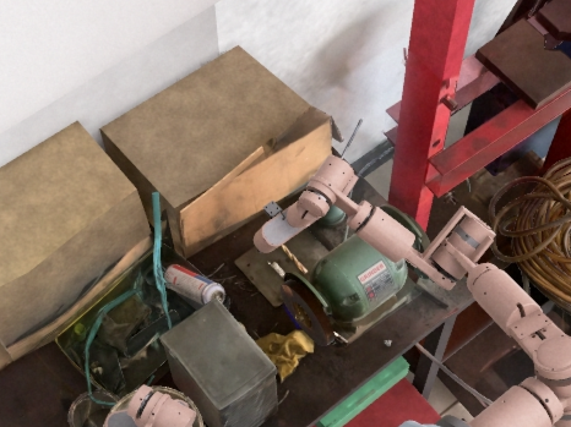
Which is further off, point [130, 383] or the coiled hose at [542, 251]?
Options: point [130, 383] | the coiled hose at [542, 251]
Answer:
the coiled hose at [542, 251]
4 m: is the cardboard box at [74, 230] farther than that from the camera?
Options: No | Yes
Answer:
No
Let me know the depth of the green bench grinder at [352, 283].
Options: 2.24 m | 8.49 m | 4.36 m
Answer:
2.24 m
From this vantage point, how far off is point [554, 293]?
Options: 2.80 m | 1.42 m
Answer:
2.80 m
